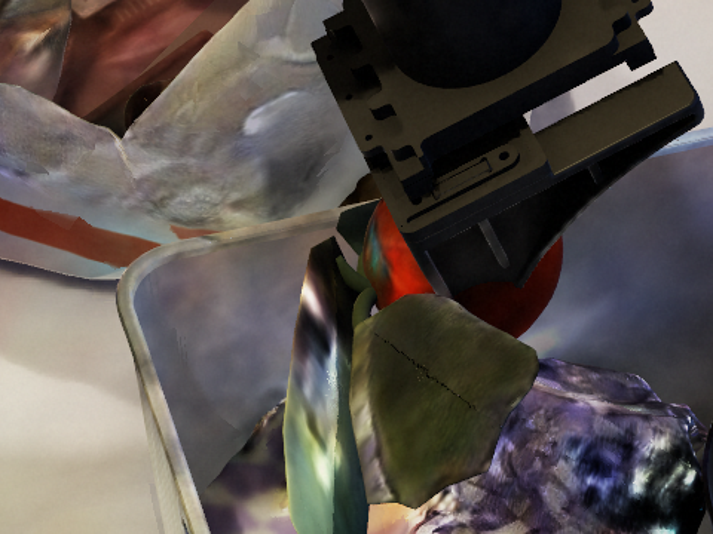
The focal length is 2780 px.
Prompt: Depth order question: does the point at (116, 254) come after the point at (562, 135) going away from the camera? Write 1 for yes and 0 for no.
Response: 1

Prompt: Estimate the distance from the camera to the point at (291, 383). Answer in cm.
Response: 85.0

Prompt: Looking at this photo, what's the depth of the point at (397, 9)? Answer in cm.
Response: 82.6

